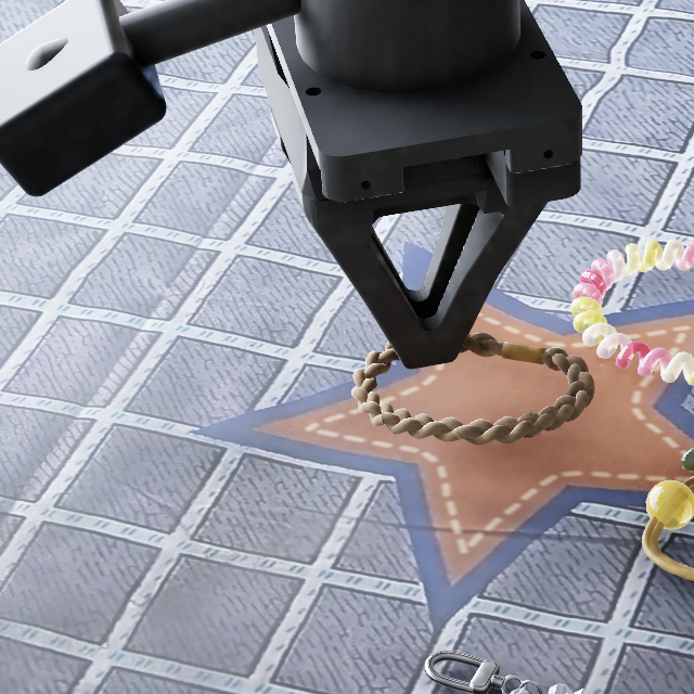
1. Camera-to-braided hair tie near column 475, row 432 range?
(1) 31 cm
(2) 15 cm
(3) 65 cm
3
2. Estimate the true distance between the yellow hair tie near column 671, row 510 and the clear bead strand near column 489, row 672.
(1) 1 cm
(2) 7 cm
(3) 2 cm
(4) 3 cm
2
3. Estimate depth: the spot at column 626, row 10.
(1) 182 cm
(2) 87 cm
2
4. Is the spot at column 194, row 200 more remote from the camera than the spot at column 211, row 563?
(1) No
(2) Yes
2
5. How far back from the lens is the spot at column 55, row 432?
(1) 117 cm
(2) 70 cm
2
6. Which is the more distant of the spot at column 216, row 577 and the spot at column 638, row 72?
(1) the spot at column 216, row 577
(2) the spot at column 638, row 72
2
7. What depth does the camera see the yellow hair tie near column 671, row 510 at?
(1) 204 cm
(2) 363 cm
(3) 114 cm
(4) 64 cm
4
